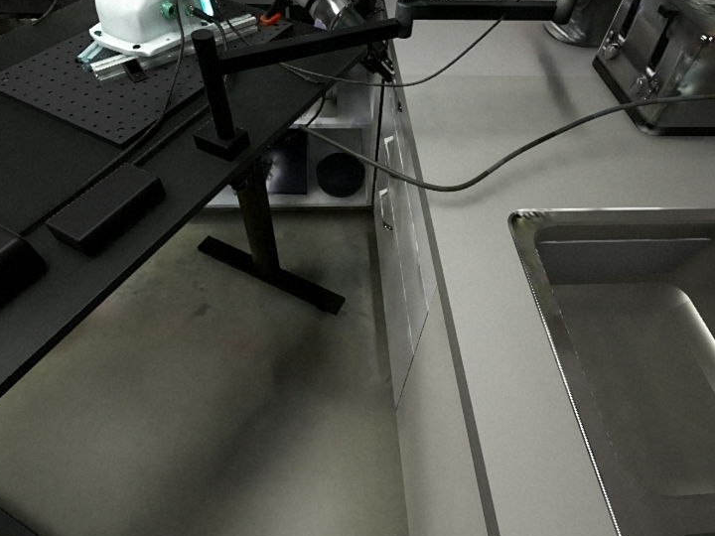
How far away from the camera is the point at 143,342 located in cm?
150.6

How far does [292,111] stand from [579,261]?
54.3 centimetres

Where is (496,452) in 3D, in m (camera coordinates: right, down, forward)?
(0.144, 0.190, 0.445)

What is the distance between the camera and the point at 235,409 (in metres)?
1.38

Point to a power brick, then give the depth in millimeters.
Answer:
(110, 199), 546 millimeters

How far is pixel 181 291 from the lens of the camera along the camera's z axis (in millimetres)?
1635

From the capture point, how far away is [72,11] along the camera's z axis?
2.937 ft

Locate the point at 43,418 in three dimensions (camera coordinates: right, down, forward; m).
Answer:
(-0.962, 0.461, 1.348)

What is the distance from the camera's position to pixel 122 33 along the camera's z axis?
72.9cm

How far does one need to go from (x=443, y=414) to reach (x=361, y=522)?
26.83 inches

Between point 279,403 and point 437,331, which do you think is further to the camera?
point 279,403

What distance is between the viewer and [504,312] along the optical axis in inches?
21.48

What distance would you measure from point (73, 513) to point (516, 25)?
171.7 centimetres

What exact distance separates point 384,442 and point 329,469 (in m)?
0.19

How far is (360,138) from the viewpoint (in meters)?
1.99

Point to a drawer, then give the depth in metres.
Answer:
(408, 233), 1.001 metres

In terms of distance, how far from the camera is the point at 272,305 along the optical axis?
1613 mm

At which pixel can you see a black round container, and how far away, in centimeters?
(336, 166), 171.2 centimeters

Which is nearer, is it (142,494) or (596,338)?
(596,338)

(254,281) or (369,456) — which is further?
(254,281)
